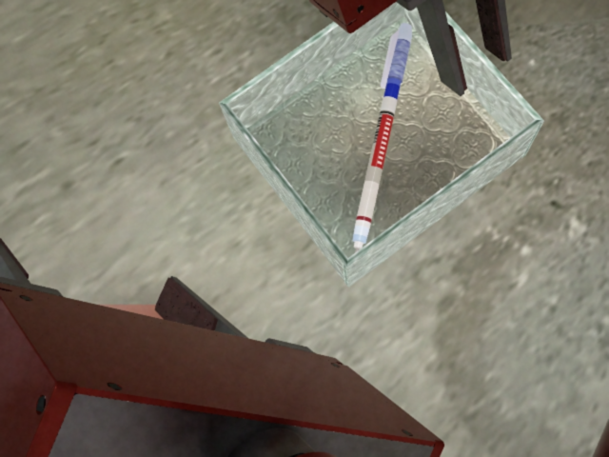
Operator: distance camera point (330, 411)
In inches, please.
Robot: approx. 11.8 in
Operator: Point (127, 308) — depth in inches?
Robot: approx. 21.6 in
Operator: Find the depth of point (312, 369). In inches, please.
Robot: approx. 13.5 in
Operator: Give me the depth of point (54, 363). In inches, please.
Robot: approx. 9.3 in
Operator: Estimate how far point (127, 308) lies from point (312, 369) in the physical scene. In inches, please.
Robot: approx. 9.3 in
